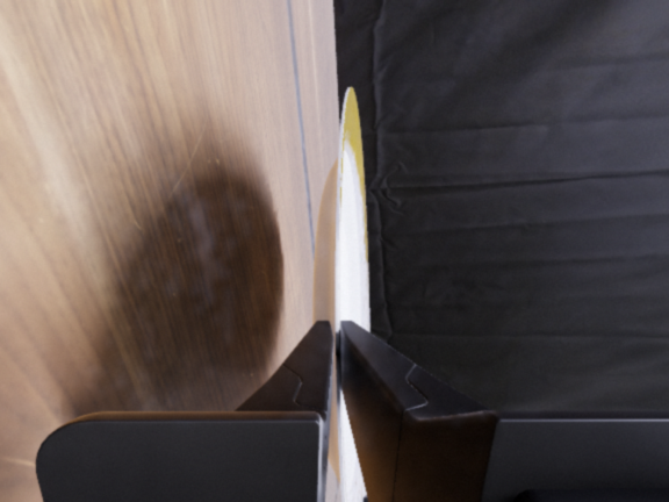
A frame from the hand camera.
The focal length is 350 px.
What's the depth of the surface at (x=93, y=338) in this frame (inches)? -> 6
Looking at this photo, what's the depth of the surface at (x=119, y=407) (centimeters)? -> 17
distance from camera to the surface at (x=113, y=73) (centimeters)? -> 16
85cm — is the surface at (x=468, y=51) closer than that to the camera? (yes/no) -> Yes
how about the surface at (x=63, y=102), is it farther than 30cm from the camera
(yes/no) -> No
